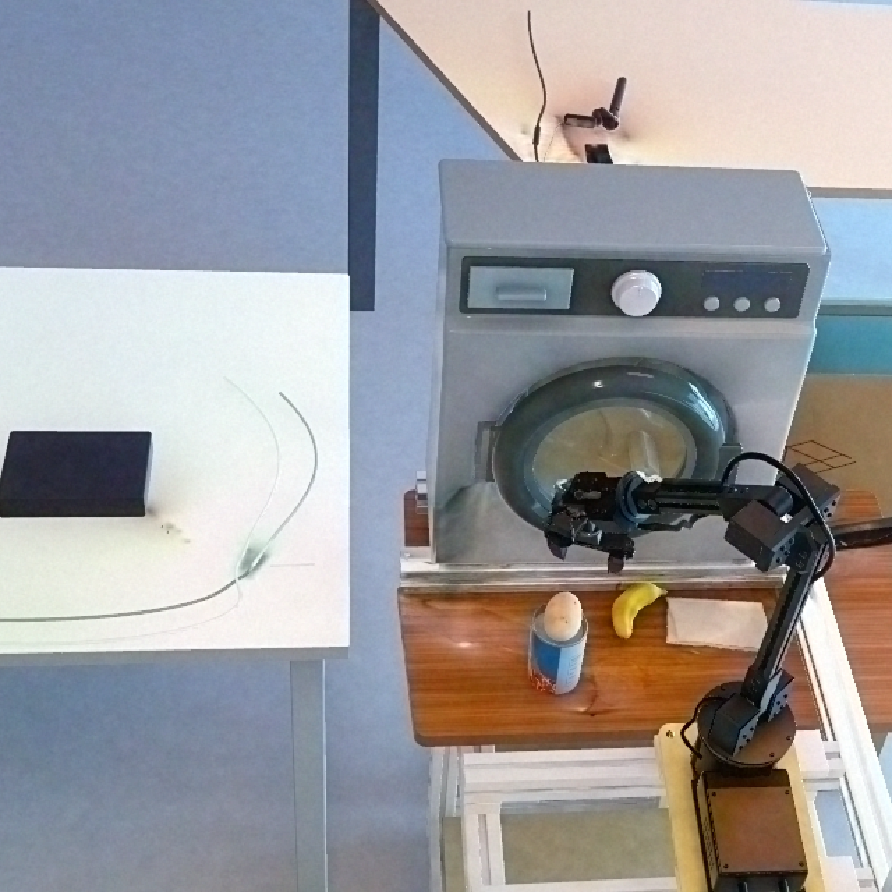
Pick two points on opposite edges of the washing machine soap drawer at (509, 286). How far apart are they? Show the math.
Physical size: about 10.2 cm
Edges: (468, 286), (571, 288)
Size in pixels = sqrt((571 - 468)^2 + (288 - 286)^2) = 103 px
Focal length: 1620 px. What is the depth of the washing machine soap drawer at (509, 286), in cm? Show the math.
Depth = focal length * physical size / size in pixels = 1620 * 10.2 / 103 = 160.4 cm
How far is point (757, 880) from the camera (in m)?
1.545
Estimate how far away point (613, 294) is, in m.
1.624
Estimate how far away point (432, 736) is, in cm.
172.9
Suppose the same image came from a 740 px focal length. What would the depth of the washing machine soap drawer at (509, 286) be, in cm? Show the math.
Depth = focal length * physical size / size in pixels = 740 * 10.2 / 103 = 73.3 cm
